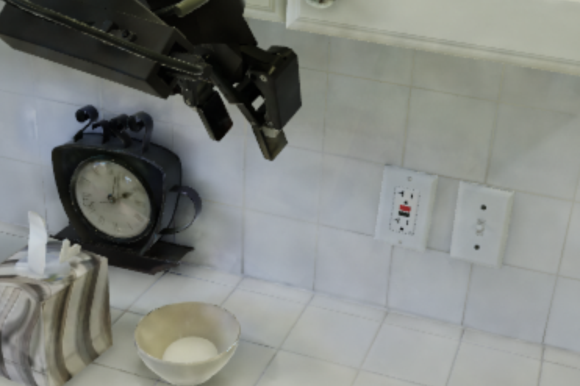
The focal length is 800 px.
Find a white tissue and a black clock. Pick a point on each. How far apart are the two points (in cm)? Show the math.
White tissue: pixel (38, 228), depth ≈ 92.6 cm
Black clock: pixel (121, 194), depth ≈ 113.8 cm
Difference in the image plane ≈ 4.6 cm
Depth difference = 113.8 − 92.6 = 21.2 cm
Total distance = √(difference in the image plane² + depth difference²) = √(4.6² + 21.2²) = 21.7 cm
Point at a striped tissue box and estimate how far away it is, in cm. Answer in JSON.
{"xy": [25, 349], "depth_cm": 91.9}
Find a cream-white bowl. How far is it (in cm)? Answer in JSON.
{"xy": [158, 339], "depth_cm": 100.0}
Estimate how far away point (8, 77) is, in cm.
117.1
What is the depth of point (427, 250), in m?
1.099
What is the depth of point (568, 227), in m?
1.031
